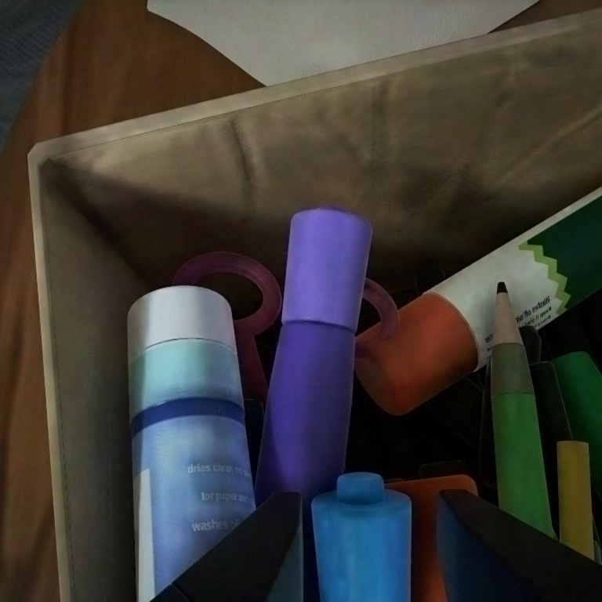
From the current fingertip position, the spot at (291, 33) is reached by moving 17 millimetres left, 109 millimetres up and 192 millimetres forward.
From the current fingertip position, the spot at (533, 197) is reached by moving 55 millimetres right, 46 millimetres up and 99 millimetres forward.
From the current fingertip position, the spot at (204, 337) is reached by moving 30 millimetres left, 22 millimetres up and 33 millimetres forward.
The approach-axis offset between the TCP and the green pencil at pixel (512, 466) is 30 millimetres.
